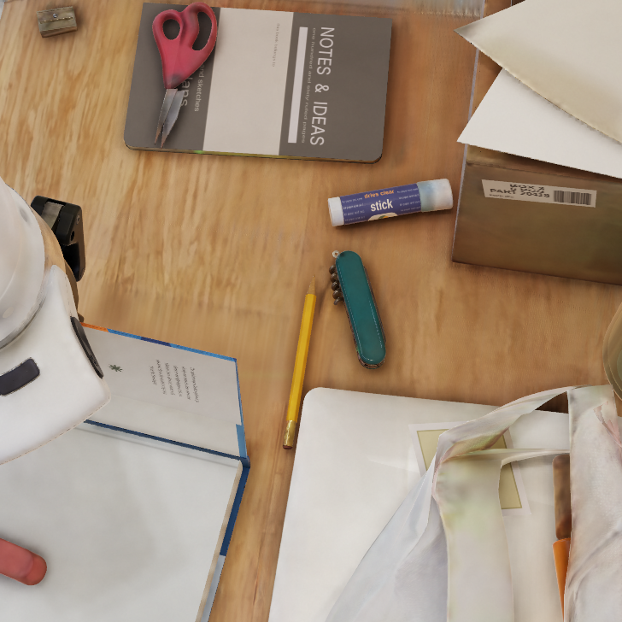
distance the glue stick seen at 437,194 and the teal pocket knife seen at 345,267
Options: 239 millimeters | 390 millimeters | 89 millimeters | 146 millimeters
Answer: 89 millimeters
Does the teal pocket knife seen at 345,267 appear deeper in the image than the paper seen at 619,14?
Options: Yes | No
Answer: Yes
Tell me how far into the scene the glue stick seen at 437,194 sits, measured from the camera.
Options: 472 millimeters | 1015 millimeters
Answer: 1015 millimeters
what is distance of pixel 462,374 to the camera
Options: 988 millimeters | 480 millimeters
Answer: 988 millimeters
Of pixel 90,170 and pixel 613,474, which one is farther from the camera?
Options: pixel 613,474 | pixel 90,170
Answer: pixel 90,170
